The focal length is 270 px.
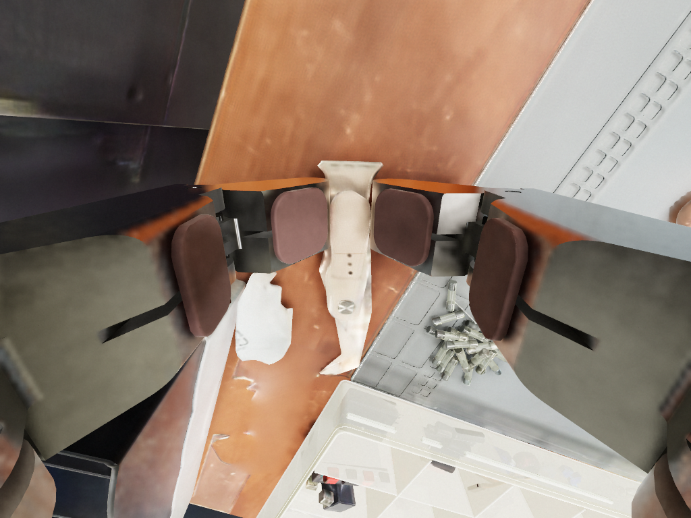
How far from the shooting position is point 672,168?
14.3cm

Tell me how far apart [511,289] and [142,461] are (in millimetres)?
128

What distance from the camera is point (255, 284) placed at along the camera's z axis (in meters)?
0.16

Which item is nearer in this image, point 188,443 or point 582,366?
point 582,366

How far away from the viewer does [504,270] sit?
2.47 inches

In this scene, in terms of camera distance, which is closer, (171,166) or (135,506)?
(135,506)

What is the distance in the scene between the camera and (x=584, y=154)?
0.461ft

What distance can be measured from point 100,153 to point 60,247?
0.32 meters

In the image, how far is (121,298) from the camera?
50 mm

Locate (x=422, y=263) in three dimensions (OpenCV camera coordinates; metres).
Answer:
(0.031, 0.002, 0.111)

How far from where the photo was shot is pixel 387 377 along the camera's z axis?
0.669 feet

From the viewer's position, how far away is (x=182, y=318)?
63mm

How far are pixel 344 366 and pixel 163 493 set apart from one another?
11.7cm

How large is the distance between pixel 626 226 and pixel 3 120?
0.33 m

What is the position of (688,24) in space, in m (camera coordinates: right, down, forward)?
(0.150, -0.103, 0.119)

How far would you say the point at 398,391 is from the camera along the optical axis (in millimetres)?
210

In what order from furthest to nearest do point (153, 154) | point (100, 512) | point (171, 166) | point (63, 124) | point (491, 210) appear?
point (171, 166)
point (153, 154)
point (63, 124)
point (100, 512)
point (491, 210)
